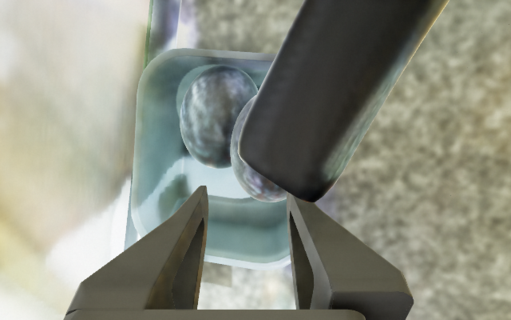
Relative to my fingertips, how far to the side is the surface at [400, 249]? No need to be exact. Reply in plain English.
My estimate is 9cm right.

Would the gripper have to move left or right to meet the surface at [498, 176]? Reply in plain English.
Right, that's it.

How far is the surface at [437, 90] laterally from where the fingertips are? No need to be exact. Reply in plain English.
11cm right, roughly.

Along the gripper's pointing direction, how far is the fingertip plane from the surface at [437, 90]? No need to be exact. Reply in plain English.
6cm from the fingertips.

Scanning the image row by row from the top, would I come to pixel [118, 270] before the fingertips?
No.

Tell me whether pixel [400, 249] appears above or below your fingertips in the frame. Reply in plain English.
Pixel [400, 249] appears below the fingertips in the frame.

